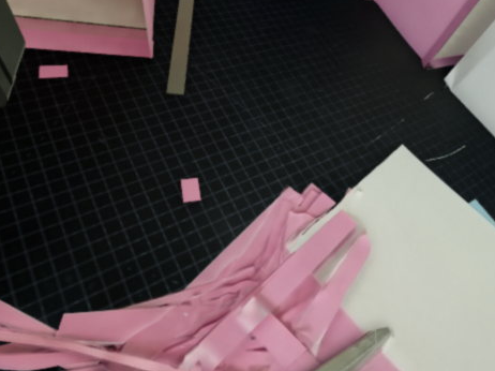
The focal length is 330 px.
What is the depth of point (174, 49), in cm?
28.6
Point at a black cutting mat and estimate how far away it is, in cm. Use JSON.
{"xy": [123, 152], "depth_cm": 23.2}
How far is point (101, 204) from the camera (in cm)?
21.1
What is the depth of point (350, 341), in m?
0.203
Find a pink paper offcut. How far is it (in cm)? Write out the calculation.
Position in the image: (260, 299)
Opposite edges: (257, 285), (277, 305)
Size in the image = √((277 - 257)² + (305 - 285)²) = 28 px
Physical size ≈ 1.7 cm
Depth = focal length · physical size / size in the image = 330 · 1.7 / 28 = 20.0 cm
